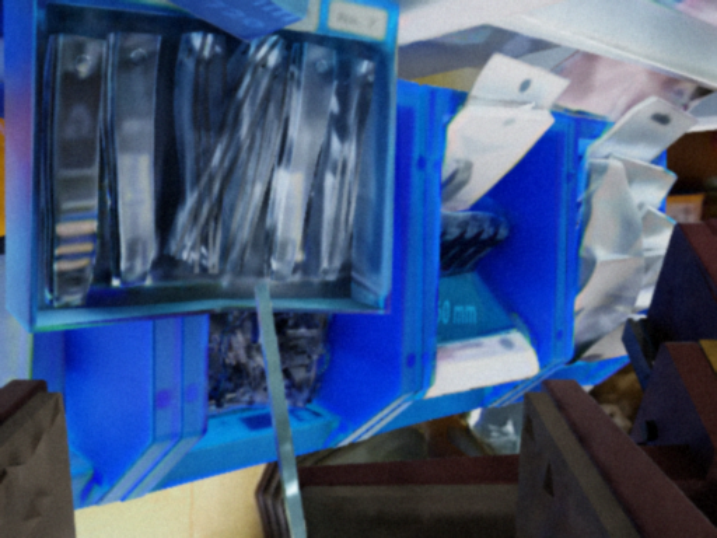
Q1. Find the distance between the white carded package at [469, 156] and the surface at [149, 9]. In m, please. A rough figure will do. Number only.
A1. 0.19

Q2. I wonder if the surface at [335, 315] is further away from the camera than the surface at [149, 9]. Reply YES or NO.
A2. YES.

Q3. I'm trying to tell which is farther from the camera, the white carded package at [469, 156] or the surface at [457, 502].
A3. white carded package at [469, 156]

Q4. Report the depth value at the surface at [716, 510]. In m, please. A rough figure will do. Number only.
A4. 0.13

